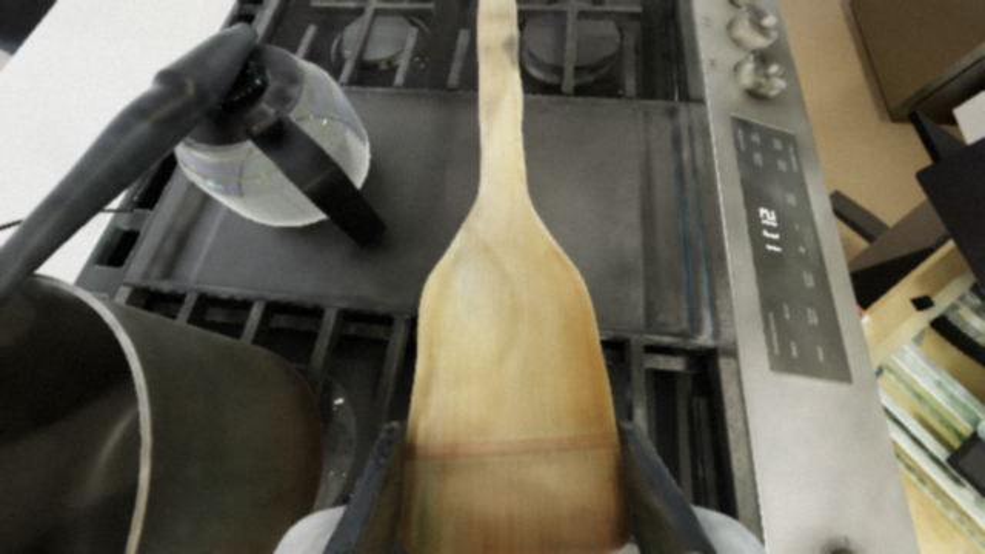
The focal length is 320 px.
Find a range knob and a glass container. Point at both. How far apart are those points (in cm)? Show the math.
Range knob: pixel (753, 66), depth: about 32.5 cm
Glass container: pixel (262, 162), depth: about 20.8 cm
Difference in the image plane: about 44.1 cm
Depth difference = 32.5 - 20.8 = 11.7 cm
Straight-line distance = sqrt(difference in the image plane^2 + depth difference^2) = sqrt(44.1^2 + 11.7^2) = 45.6 cm
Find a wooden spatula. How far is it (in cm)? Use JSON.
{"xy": [488, 447], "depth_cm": 8.9}
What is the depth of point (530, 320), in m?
0.105
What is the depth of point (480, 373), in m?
0.098
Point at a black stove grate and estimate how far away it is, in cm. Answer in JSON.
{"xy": [350, 66], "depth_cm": 33.9}
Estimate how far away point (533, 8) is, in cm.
35.3
